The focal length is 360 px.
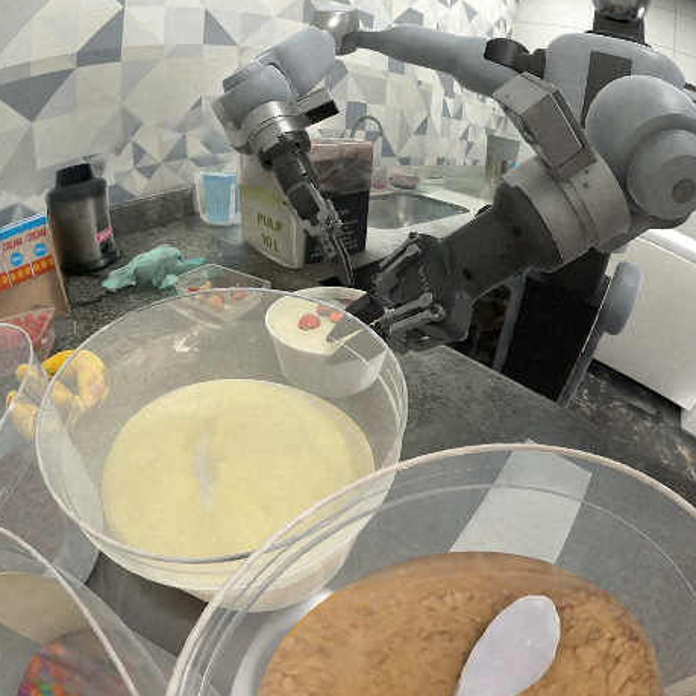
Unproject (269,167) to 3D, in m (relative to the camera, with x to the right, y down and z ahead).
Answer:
(-0.100, -0.224, 0.402)

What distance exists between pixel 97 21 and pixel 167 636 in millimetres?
1086

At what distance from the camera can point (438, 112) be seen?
59.32 inches

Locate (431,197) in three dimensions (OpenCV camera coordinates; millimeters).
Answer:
(313, -565, 1247)

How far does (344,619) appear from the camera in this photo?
0.121 metres

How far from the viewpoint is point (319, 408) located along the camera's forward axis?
24.8cm

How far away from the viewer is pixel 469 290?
0.224m

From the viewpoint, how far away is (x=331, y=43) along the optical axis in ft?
1.557

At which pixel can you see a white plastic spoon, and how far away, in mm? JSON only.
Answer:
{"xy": [508, 664], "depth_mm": 91}

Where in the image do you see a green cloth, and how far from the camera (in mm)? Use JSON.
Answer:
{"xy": [150, 269], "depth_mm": 519}

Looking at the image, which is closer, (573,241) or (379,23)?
(573,241)

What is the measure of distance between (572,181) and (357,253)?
555 millimetres

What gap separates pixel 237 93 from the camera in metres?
0.358

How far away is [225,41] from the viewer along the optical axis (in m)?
0.696

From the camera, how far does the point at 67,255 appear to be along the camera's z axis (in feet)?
1.818

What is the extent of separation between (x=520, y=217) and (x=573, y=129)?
0.205ft

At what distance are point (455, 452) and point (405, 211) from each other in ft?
4.455

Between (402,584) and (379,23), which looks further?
(379,23)

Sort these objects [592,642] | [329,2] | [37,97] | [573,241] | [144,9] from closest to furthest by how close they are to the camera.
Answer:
1. [592,642]
2. [573,241]
3. [37,97]
4. [144,9]
5. [329,2]
